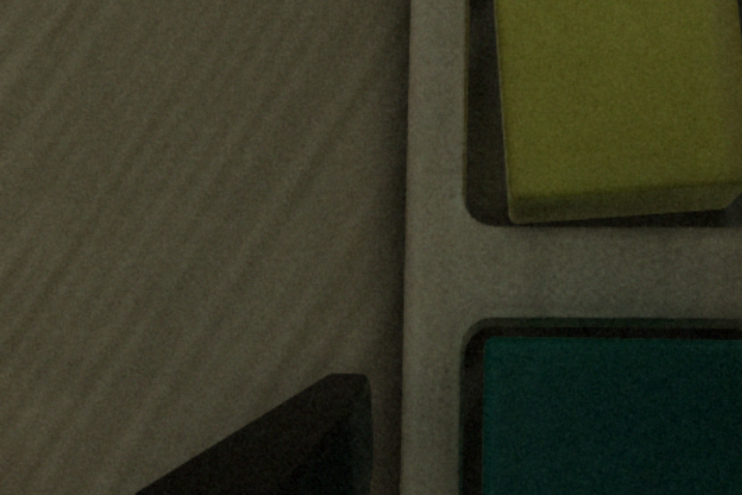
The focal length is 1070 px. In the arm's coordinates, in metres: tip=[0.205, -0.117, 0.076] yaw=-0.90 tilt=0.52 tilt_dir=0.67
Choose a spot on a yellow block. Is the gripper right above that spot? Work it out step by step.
Yellow block: at (628, 102)
Spot straight below the gripper: (612, 426)
Offset right in the image: about 0.003 m
Offset up in the image: about 0.040 m
Image right, in the arm's axes = (cos(yaw), sin(yaw)) = (cos(-0.90), sin(-0.90)) = (0.622, -0.783)
Image up, in the arm's axes = (-sin(yaw), cos(yaw)) = (0.783, 0.622)
Move = offset right * image right + offset up * image up = 0.003 * (0.622, -0.783) + 0.040 * (0.783, 0.622) = (0.033, 0.023) m
New position = tip + move = (0.205, -0.117) + (0.033, 0.023) = (0.238, -0.094) m
Distance to move = sqrt(0.033^2 + 0.023^2) = 0.040 m
Lined up (within 0.02 m)? 0.040 >= 0.02, so no
